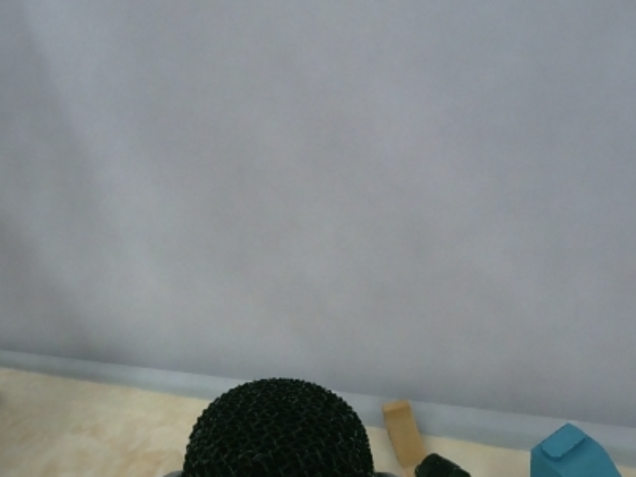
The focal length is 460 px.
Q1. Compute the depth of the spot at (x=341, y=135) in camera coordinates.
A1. 35.3 centimeters.

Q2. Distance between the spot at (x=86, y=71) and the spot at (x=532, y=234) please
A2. 39.2 centimeters.

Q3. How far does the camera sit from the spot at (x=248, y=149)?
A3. 38.2 centimeters.

